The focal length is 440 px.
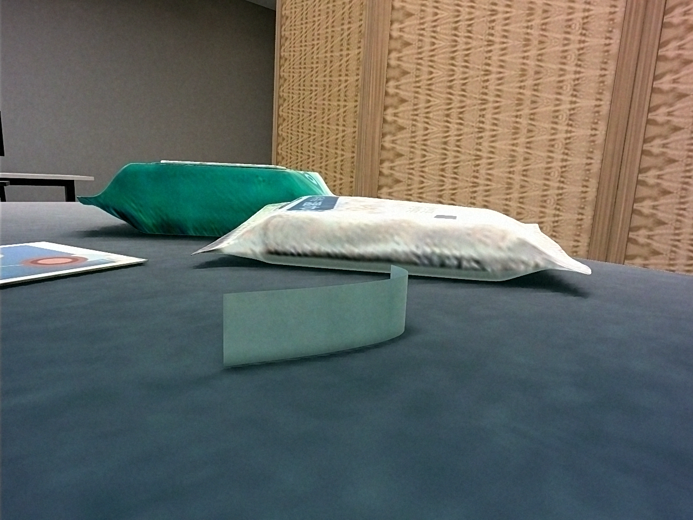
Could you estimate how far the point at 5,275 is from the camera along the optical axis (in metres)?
0.183

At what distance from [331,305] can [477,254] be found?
0.387ft

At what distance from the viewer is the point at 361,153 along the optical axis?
935 millimetres

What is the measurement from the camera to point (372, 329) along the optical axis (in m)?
0.127

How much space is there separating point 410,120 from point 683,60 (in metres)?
0.468

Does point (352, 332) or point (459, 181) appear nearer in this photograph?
point (352, 332)

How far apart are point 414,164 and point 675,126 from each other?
0.454m

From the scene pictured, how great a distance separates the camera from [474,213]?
0.853ft

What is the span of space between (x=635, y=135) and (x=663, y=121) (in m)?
0.048

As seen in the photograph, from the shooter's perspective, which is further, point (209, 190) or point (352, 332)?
point (209, 190)

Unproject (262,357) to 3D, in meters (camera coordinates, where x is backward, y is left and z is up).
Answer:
(-0.113, 0.022, -0.025)

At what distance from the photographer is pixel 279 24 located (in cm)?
123.9

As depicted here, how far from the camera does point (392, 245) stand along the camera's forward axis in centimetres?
22.0

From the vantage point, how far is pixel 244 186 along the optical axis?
12.25 inches

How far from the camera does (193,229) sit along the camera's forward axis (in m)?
0.336

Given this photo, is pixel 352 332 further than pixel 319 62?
No

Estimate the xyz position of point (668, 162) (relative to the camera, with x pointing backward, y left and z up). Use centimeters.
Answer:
(-76.4, -56.4, 17.1)
